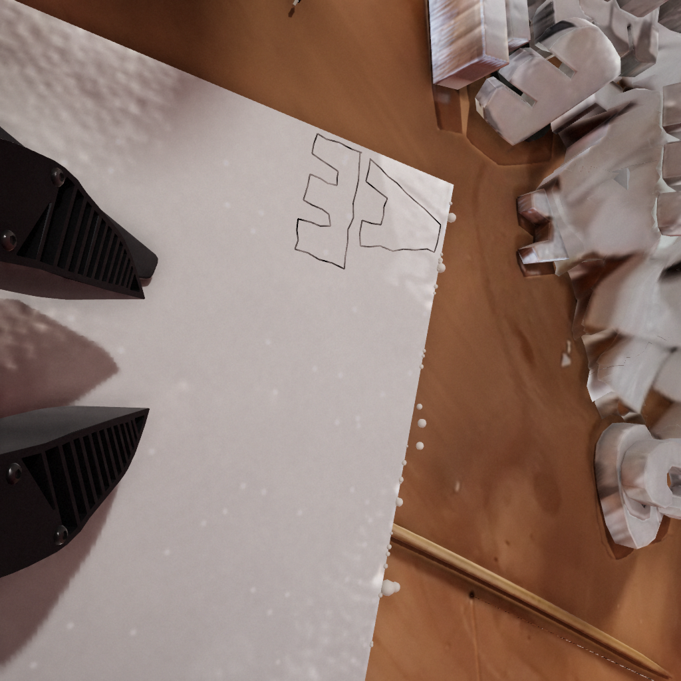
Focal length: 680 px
The surface at 48,279 is at a depth of 14.7 cm.
Relative to the camera, the little white letter at 532,201 sits at a depth of 32.8 cm.
In the comparison between the single wooden skewer at 438,551 and the surface at 365,417, the closer to the camera is the surface at 365,417.
Between the little white letter at 532,201 and the single wooden skewer at 438,551, the distance is 17.0 cm.
The surface at 572,36 appears at a camera distance of 29.3 cm.
The picture puts the surface at 438,242 at a depth of 27.3 cm.
The depth of the surface at 60,301 is 19.8 cm.
The surface at 564,238 sits 33.8 cm from the camera.
